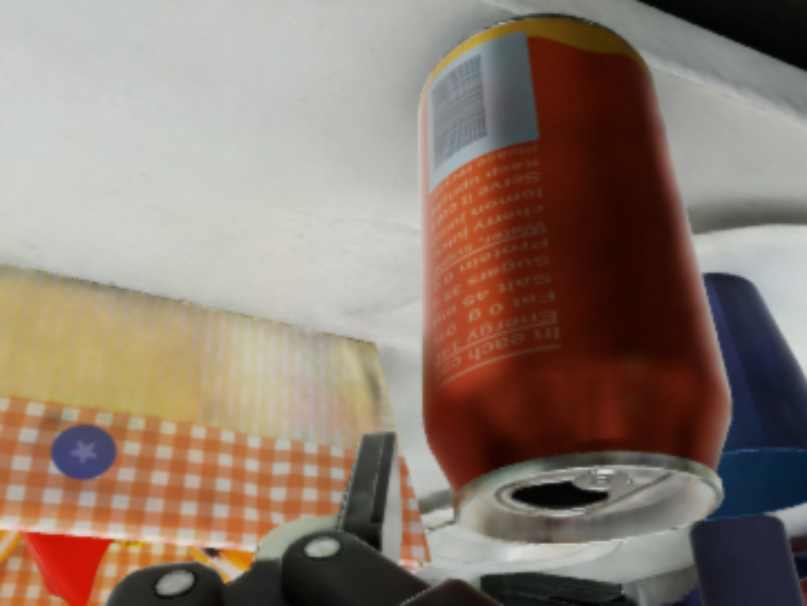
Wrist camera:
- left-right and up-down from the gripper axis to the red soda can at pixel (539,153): 0.5 inches left, 2.3 inches up
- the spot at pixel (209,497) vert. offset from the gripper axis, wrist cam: 2.6 inches down
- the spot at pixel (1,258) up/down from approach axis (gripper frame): 0.4 inches up
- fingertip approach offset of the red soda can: 0.8 inches
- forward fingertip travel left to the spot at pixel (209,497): 3.8 inches
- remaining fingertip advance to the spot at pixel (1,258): 5.3 inches
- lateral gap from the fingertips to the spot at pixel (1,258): 7.7 inches left
